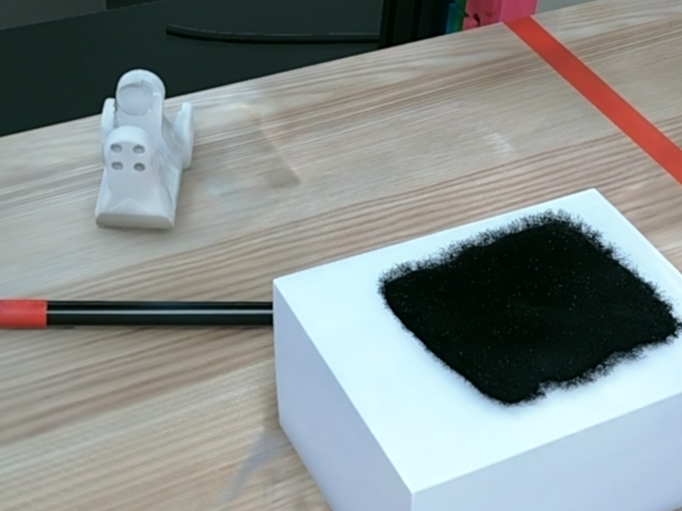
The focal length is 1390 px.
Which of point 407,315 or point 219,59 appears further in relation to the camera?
point 219,59

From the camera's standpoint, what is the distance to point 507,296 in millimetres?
526

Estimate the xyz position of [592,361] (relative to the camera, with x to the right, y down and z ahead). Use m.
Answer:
(0.092, 0.039, 0.502)

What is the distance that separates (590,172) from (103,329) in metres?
0.273

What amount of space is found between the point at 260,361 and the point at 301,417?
66 mm

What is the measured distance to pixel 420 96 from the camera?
771mm

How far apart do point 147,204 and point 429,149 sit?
16.6 cm

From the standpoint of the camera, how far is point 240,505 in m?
0.544

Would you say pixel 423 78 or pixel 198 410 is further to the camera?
pixel 423 78

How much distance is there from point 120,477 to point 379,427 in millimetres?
130

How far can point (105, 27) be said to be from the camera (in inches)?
47.98

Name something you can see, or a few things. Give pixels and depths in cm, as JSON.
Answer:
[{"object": "white holder stand", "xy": [134, 154], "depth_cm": 62.6}, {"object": "black fur cloth", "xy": [559, 290], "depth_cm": 52.9}]

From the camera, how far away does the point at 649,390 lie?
1.638 ft

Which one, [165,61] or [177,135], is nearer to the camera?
[177,135]

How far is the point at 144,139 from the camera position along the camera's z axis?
625 mm

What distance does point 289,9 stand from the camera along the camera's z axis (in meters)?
1.265

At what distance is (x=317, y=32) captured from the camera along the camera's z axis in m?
1.239

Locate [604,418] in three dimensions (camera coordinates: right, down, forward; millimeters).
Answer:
(93, 58, 488)
